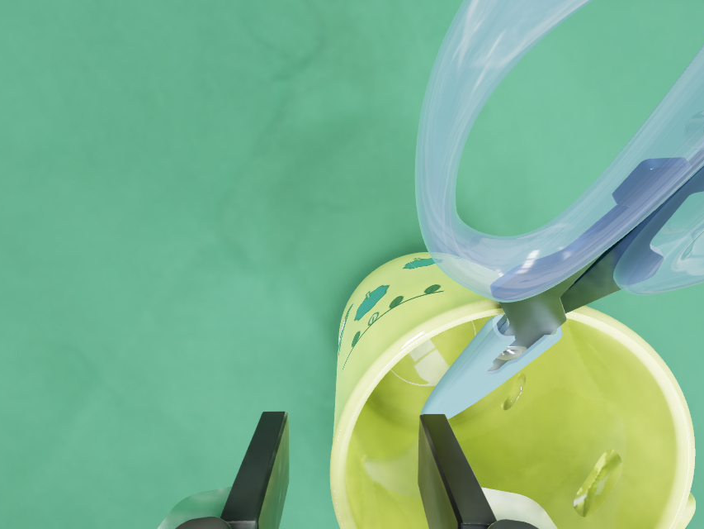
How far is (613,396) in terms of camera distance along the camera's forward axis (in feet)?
0.37

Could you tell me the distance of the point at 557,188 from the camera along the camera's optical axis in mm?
174

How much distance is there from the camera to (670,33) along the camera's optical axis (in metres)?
0.17

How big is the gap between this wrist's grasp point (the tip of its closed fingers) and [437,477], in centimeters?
3.0

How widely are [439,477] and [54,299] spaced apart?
186 millimetres

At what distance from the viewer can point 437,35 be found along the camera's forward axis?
16.3 centimetres

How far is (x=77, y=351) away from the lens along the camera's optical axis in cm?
17.9

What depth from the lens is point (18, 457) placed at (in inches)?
7.37

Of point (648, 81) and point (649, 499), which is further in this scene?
point (648, 81)

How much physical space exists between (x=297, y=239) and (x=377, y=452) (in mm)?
95

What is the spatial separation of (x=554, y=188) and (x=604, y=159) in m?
0.03

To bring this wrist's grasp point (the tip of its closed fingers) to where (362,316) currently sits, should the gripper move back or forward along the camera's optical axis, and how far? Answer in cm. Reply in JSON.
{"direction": "forward", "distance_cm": 2.3}

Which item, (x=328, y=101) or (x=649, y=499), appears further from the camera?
(x=328, y=101)

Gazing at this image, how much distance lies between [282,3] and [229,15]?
0.02m

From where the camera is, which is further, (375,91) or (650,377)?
(375,91)

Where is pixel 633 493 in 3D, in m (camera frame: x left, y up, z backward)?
(-0.075, -0.061, -0.103)

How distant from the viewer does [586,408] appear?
0.13 meters

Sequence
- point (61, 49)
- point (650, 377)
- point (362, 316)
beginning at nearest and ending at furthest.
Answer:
point (650, 377) < point (362, 316) < point (61, 49)

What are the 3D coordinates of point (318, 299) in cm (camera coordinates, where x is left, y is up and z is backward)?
(1.6, -1.7, -18.0)

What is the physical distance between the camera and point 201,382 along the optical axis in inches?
7.26

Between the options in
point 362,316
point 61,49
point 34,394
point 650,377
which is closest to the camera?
point 650,377

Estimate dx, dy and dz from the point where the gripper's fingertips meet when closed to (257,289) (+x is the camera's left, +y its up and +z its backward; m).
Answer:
(0.044, 0.038, -0.071)

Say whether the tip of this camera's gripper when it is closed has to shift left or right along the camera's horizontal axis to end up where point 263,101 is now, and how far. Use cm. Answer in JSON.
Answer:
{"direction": "left", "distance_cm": 3.8}

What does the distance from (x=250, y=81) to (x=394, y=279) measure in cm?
10.4

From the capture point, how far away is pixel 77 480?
18.9cm

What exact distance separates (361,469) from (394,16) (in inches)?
6.81

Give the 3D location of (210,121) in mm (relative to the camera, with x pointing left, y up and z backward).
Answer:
(61, 61, -164)
